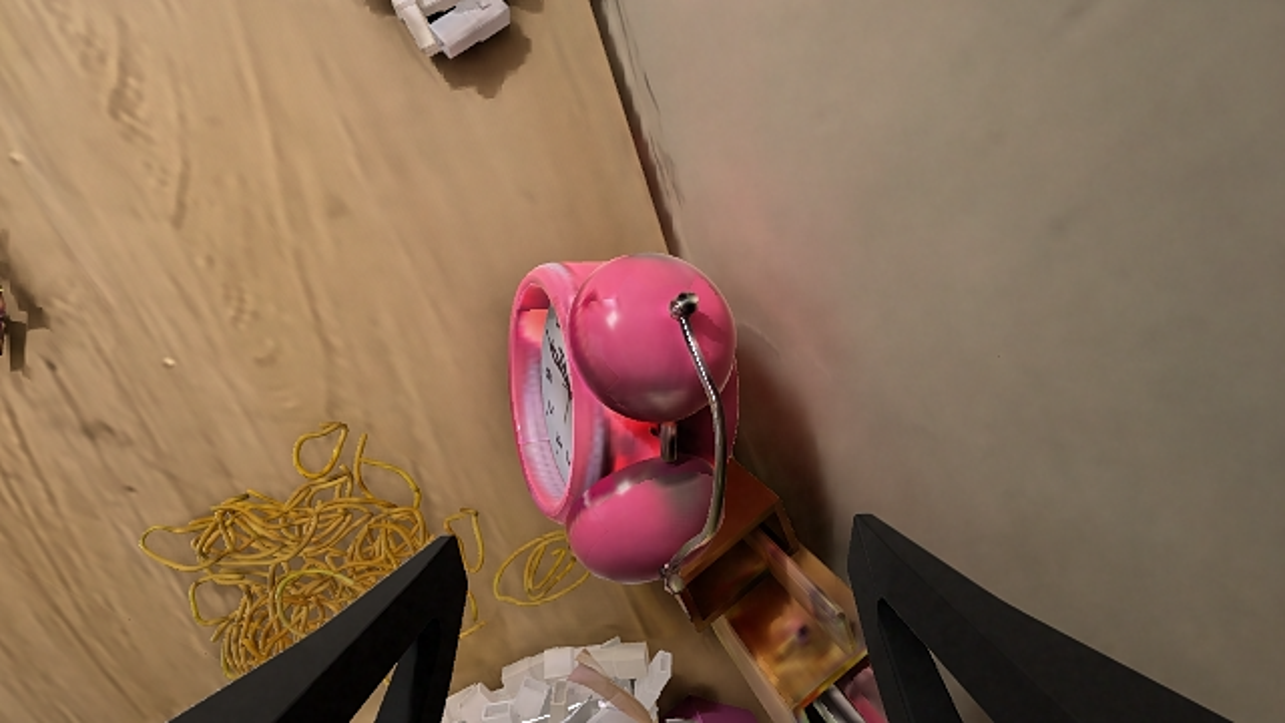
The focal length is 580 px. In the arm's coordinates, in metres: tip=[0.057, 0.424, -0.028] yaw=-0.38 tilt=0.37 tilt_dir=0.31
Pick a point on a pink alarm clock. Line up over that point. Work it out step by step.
Pink alarm clock: pixel (639, 334)
Going straight down, the gripper lands at: (596, 447)
Offset right in the picture: about 0.010 m
Offset up in the picture: about 0.034 m
Picture right, in the arm's axes = (cos(yaw), sin(yaw)) = (cos(-0.38), sin(-0.38)) = (0.929, -0.371)
Picture up, in the arm's axes = (-sin(yaw), cos(yaw)) = (0.371, 0.929)
Move = offset right * picture right + offset up * picture up = 0.010 * (0.929, -0.371) + 0.034 * (0.371, 0.929) = (0.022, 0.028) m
Goal = tip + move = (0.057, 0.424) + (0.022, 0.028) = (0.079, 0.452) m
Length of the move = sqrt(0.022^2 + 0.028^2) = 0.036 m
Lined up to begin with (within 0.02 m)? 0.036 >= 0.02, so no
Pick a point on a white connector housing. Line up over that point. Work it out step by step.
White connector housing: pixel (466, 33)
Going straight down, the gripper lands at: (596, 447)
Offset right in the picture: about -0.022 m
Offset up in the picture: about 0.127 m
Picture right, in the arm's axes = (cos(yaw), sin(yaw)) = (cos(-0.38), sin(-0.38)) = (0.929, -0.371)
Picture up, in the arm's axes = (-sin(yaw), cos(yaw)) = (0.371, 0.929)
Move = offset right * picture right + offset up * picture up = -0.022 * (0.929, -0.371) + 0.127 * (0.371, 0.929) = (0.027, 0.126) m
Goal = tip + move = (0.057, 0.424) + (0.027, 0.126) = (0.084, 0.550) m
Length of the move = sqrt(0.027^2 + 0.126^2) = 0.129 m
Lined up to begin with (within 0.02 m)? 0.129 >= 0.02, so no
